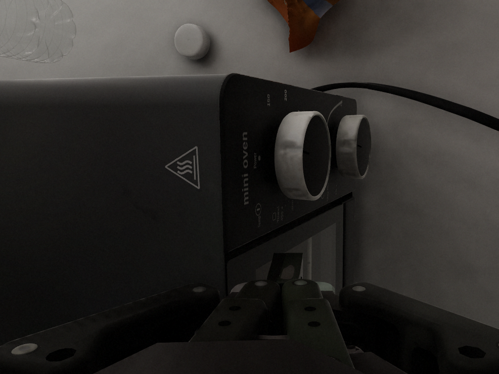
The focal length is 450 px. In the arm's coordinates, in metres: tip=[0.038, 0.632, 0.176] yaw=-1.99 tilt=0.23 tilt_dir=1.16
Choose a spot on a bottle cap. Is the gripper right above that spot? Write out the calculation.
Bottle cap: at (194, 37)
Spot straight below the gripper: (340, 218)
Offset right in the picture ≈ -0.129 m
Offset up in the picture ≈ 0.136 m
Picture right, in the arm's axes = (cos(yaw), sin(yaw)) = (cos(-1.99), sin(-1.99)) = (-0.407, -0.913)
Picture up, in the arm's axes = (-sin(yaw), cos(yaw)) = (0.913, -0.407)
Move = offset right · picture right + offset up · picture up = -0.129 · (-0.407, -0.913) + 0.136 · (0.913, -0.407) = (0.177, 0.062) m
Goal = tip + move = (0.038, 0.632) + (0.177, 0.062) = (0.215, 0.694) m
Distance to move = √(0.177² + 0.062²) = 0.188 m
Lined up (within 0.02 m)? 0.188 ≥ 0.02, so no
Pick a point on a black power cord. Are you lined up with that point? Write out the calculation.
Black power cord: at (441, 104)
Spot straight below the gripper: (340, 218)
Offset right in the picture ≈ 0.065 m
Offset up in the picture ≈ 0.077 m
Picture right, in the arm's axes = (cos(yaw), sin(yaw)) = (cos(-1.99), sin(-1.99)) = (-0.407, -0.913)
Picture up, in the arm's axes = (-sin(yaw), cos(yaw)) = (0.913, -0.407)
Move = offset right · picture right + offset up · picture up = 0.065 · (-0.407, -0.913) + 0.077 · (0.913, -0.407) = (0.044, -0.091) m
Goal = tip + move = (0.038, 0.632) + (0.044, -0.091) = (0.082, 0.541) m
Distance to move = √(0.044² + (-0.091)²) = 0.101 m
Lined up (within 0.02 m)? 0.101 ≥ 0.02, so no
